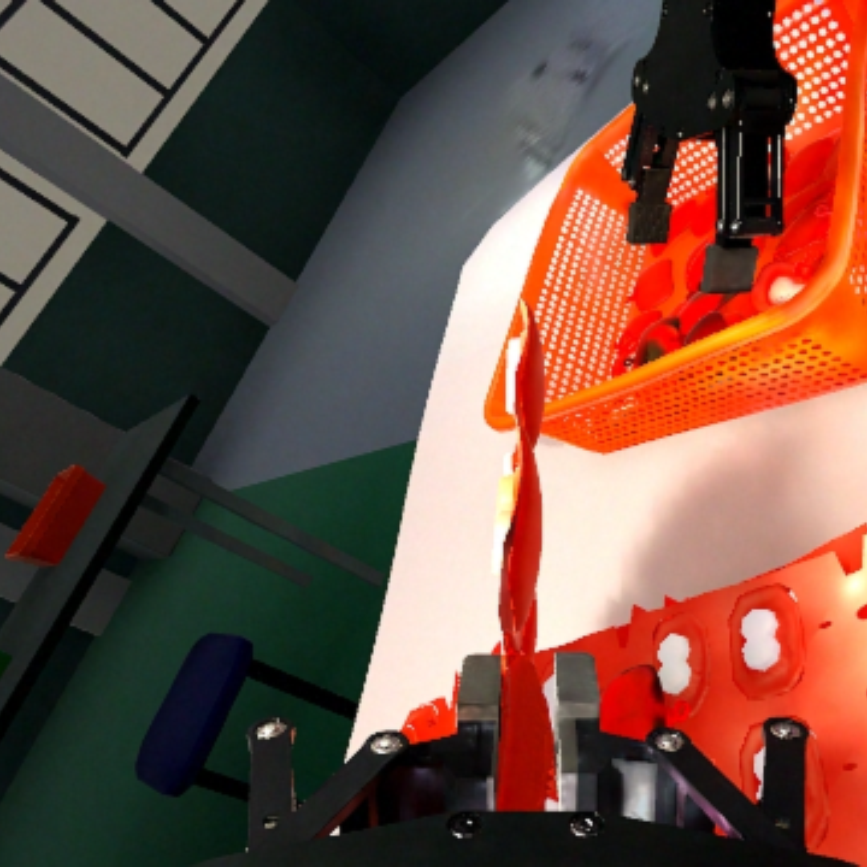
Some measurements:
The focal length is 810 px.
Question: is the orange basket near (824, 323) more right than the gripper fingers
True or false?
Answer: True.

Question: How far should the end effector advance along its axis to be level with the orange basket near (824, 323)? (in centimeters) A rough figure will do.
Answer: 24

